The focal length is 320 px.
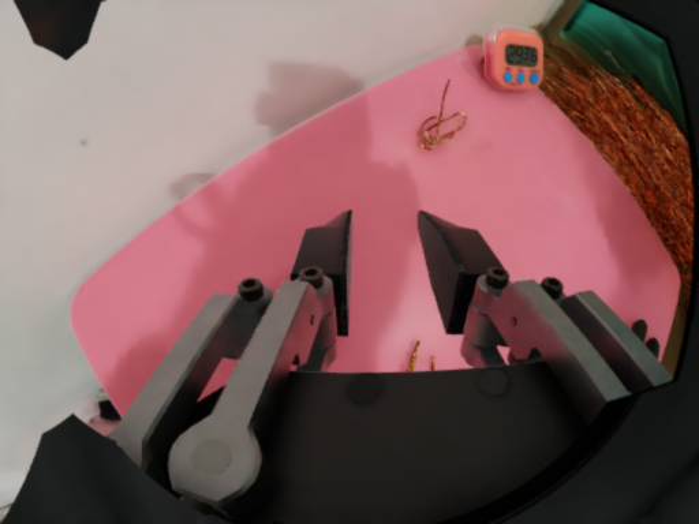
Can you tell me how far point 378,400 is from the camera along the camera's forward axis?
0.140 feet

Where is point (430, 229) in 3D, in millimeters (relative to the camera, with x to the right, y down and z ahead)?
(27, -11, 106)

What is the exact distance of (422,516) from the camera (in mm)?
28

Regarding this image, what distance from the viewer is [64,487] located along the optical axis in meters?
0.009

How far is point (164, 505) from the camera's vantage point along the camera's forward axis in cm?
1.1

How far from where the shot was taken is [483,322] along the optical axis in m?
0.070

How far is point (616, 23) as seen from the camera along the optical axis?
25.4 cm

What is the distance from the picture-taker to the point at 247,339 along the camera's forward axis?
5.9cm

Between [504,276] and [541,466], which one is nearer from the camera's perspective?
[541,466]

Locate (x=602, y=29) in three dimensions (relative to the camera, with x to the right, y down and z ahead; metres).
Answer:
(0.364, -0.334, 0.277)

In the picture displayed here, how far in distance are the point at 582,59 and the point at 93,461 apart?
0.590 metres

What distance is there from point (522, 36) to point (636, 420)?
0.344 meters

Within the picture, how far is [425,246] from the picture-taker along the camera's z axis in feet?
0.381

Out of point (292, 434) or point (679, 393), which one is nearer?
point (679, 393)

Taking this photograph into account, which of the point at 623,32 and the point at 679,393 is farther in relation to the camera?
the point at 623,32

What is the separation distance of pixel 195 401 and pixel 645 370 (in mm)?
69

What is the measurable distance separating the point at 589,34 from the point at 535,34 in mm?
219
